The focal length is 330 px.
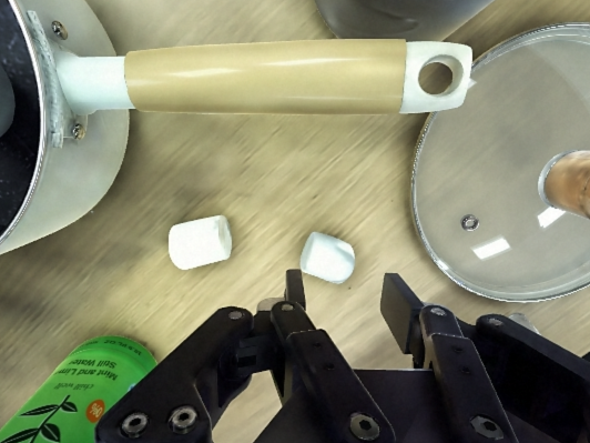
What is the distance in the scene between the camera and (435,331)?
0.11 meters

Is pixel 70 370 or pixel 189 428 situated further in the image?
pixel 70 370

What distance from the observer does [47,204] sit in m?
0.14

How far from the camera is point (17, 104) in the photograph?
0.19 m

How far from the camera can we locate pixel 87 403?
17.5 cm

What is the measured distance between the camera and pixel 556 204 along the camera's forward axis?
18.6cm

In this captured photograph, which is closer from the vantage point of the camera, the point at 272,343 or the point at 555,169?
the point at 272,343

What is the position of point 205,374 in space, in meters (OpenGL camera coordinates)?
(-0.025, -0.042, -0.091)

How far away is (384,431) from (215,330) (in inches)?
2.29

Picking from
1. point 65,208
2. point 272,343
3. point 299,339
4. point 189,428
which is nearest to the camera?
point 189,428

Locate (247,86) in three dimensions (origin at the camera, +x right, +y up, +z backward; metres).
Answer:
(-0.017, 0.047, -0.118)

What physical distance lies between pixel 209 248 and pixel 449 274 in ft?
0.51

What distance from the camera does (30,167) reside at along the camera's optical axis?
0.20m

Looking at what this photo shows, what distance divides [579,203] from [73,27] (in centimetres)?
24.9

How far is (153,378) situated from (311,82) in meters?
0.10

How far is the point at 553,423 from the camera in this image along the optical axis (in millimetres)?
99

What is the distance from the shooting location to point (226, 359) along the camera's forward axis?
0.367 feet
